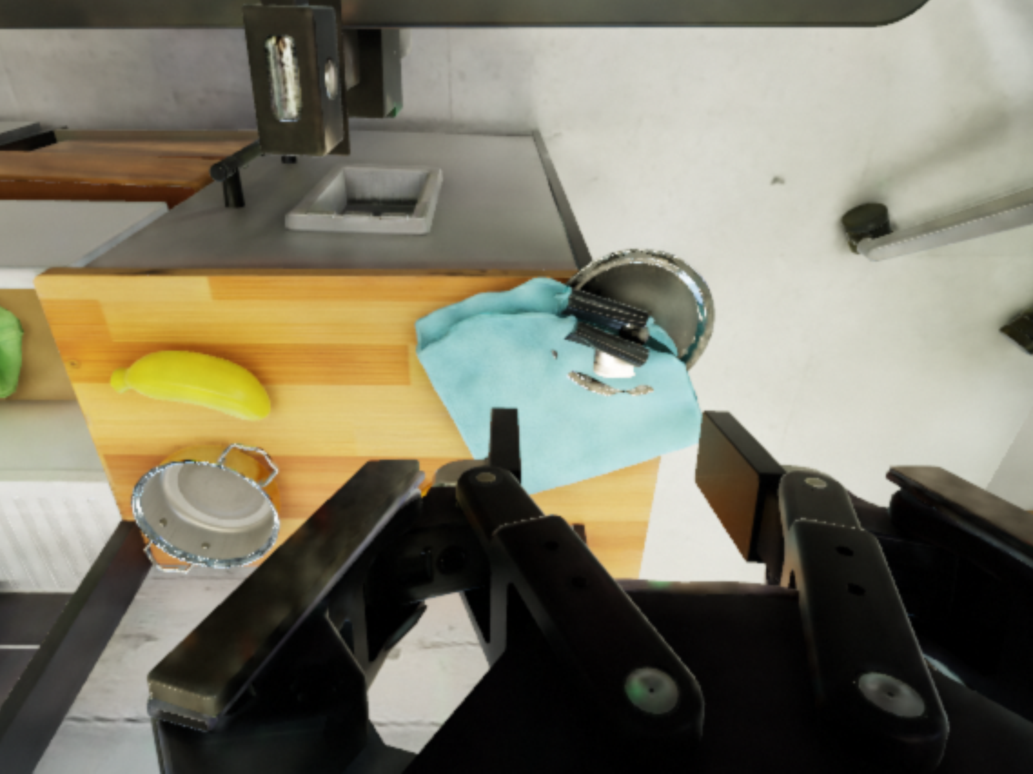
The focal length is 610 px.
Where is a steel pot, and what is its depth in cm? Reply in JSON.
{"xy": [224, 513], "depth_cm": 45.3}
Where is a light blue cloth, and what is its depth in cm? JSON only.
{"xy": [507, 351], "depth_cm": 37.6}
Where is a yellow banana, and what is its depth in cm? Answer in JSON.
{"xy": [231, 386], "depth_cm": 37.0}
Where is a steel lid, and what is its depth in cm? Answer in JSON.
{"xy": [676, 313], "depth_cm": 36.2}
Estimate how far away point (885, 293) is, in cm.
99.5
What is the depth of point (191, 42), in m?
0.818
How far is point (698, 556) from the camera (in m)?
1.290
